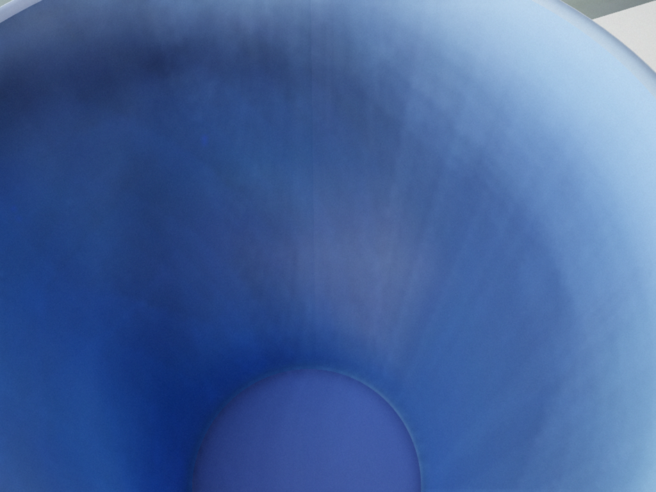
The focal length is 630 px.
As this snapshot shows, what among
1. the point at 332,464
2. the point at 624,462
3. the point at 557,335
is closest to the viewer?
the point at 624,462

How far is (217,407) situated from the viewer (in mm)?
145

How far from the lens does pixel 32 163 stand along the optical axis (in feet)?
0.26

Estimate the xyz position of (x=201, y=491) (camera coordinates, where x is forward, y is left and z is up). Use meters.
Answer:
(0.136, 0.027, -0.053)

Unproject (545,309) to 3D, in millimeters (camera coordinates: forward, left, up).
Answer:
(85, -30, -9)

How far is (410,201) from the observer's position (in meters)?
0.10

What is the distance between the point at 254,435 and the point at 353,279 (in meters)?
0.05

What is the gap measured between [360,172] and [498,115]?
0.03 meters

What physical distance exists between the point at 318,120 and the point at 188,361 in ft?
0.20

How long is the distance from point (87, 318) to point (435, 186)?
58 mm

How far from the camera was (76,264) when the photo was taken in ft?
0.30

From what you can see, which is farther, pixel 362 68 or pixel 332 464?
pixel 332 464

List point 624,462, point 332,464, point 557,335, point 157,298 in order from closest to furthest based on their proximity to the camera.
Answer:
point 624,462, point 557,335, point 157,298, point 332,464

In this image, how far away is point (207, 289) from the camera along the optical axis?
120 mm

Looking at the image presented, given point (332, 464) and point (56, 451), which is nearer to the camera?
point (56, 451)

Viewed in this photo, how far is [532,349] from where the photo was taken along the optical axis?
0.09m

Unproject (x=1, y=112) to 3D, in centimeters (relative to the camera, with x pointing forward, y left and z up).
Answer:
(7.3, 3.8, 1.6)

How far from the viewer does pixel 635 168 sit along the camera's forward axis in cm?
6.5

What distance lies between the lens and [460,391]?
0.12 m

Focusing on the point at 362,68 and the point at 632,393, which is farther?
the point at 362,68

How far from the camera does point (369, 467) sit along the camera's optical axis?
0.14 m

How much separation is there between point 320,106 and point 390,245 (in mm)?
30

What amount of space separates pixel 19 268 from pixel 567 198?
2.76 inches
